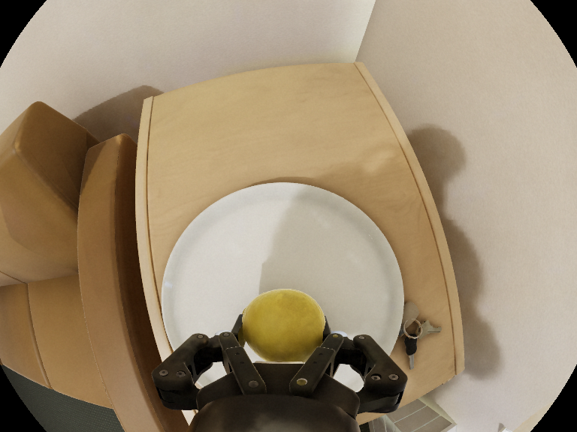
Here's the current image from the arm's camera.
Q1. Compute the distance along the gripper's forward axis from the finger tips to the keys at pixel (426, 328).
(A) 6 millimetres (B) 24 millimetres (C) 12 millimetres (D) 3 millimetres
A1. B

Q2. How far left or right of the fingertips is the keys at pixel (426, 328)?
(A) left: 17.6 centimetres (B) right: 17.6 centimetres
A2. B

